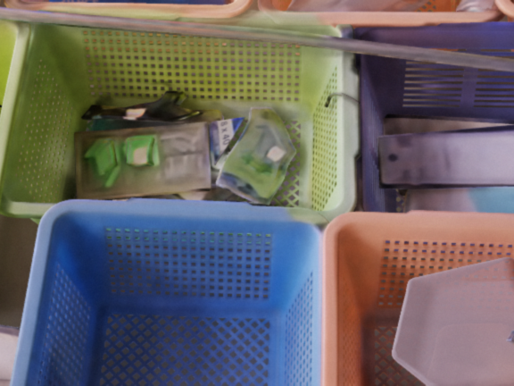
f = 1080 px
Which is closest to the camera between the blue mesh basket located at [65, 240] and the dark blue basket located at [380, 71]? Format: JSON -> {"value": "blue mesh basket"}
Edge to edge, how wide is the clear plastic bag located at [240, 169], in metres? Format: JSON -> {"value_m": 0.07}
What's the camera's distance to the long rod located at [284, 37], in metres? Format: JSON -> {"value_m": 1.18}
